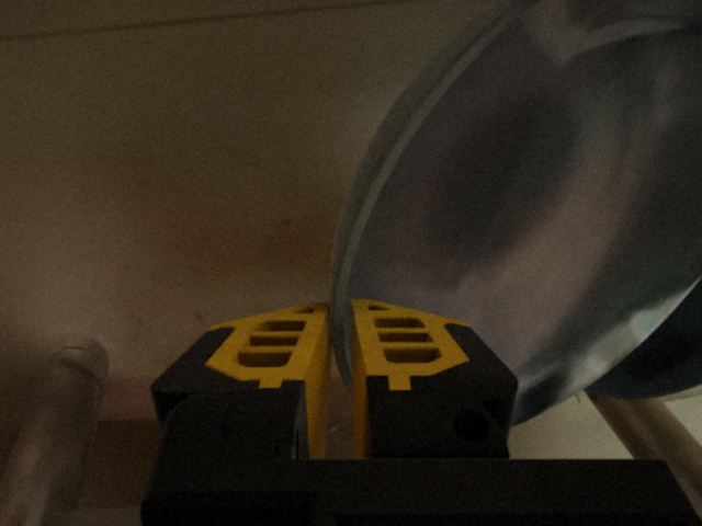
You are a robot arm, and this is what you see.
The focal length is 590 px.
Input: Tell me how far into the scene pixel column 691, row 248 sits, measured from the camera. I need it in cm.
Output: 22.7cm
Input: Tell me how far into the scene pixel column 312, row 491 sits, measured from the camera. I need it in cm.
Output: 7.4cm
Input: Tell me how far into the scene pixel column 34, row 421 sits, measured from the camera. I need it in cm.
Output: 35.1cm
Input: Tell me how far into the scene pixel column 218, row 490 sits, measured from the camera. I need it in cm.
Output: 7.5cm
